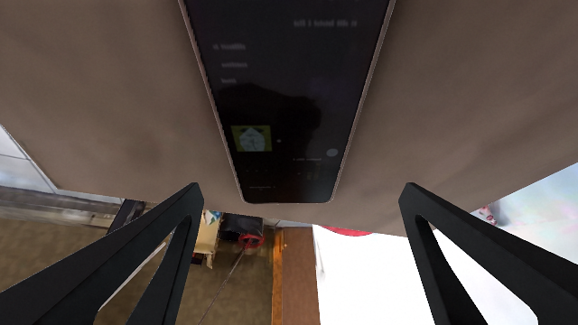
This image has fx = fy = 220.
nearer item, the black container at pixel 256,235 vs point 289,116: point 289,116
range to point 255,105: 11.2 cm
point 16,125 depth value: 13.2 cm
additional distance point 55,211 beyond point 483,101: 116.2 cm
